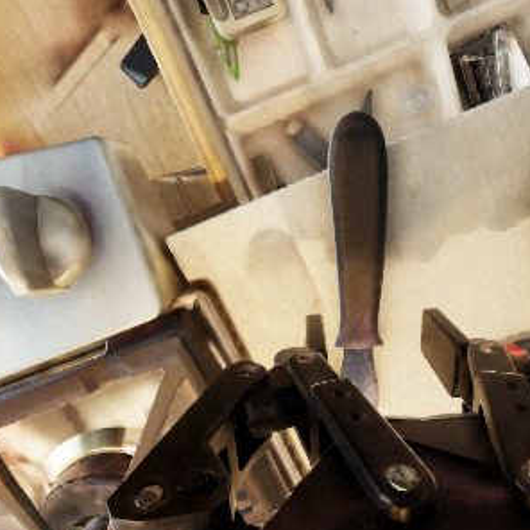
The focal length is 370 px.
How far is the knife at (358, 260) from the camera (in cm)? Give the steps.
True span ≈ 2.7 cm
Endpoints: (337, 260), (384, 260)
Span in pixels = 384 - 337 = 47 px
Distance = focal length · true span / span in pixels = 370 · 2.7 / 47 = 21.3 cm
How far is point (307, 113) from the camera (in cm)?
34.3
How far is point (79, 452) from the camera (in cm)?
28.9
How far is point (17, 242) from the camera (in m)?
0.18
